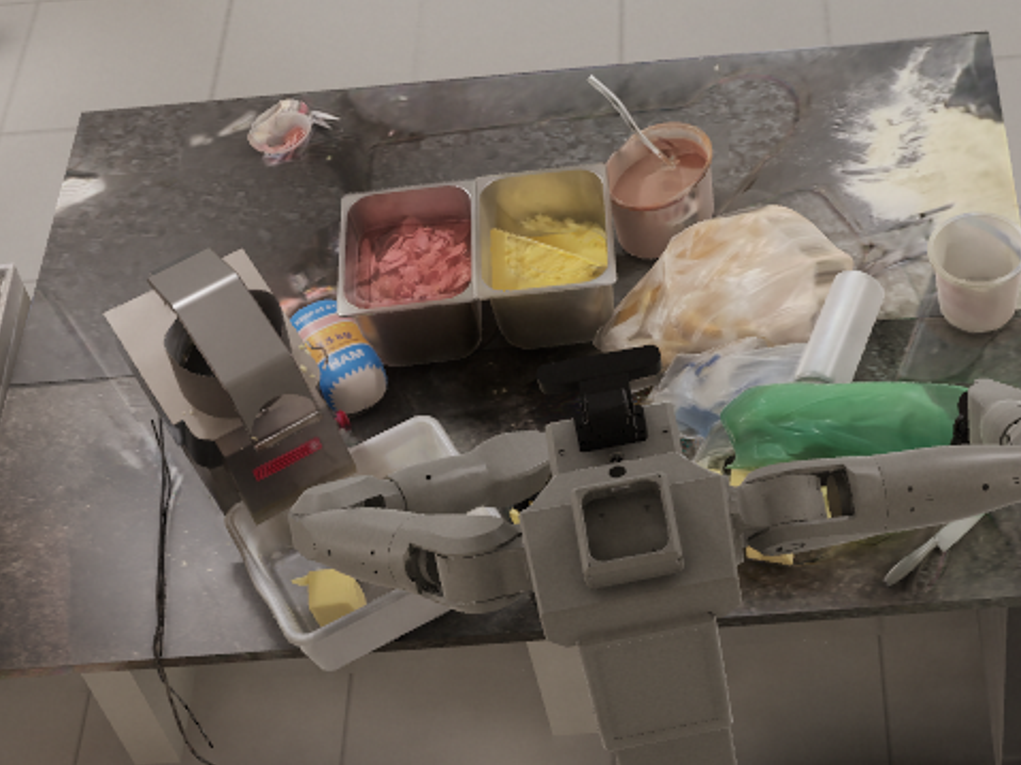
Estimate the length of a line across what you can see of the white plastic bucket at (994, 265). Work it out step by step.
Actual size ≈ 23.3 cm
Edges: (978, 211), (978, 331)
Apparent size = 331 − 211 = 120 px
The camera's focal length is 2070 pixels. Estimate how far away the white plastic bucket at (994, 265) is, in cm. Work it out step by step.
Depth = focal length × actual size ÷ apparent size = 2070 × 23.3 ÷ 120 = 401.9 cm
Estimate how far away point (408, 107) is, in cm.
454.5
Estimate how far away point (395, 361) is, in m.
4.002
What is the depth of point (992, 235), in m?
4.020
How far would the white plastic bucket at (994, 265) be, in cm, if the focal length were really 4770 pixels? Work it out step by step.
Depth = focal length × actual size ÷ apparent size = 4770 × 23.3 ÷ 120 = 926.2 cm
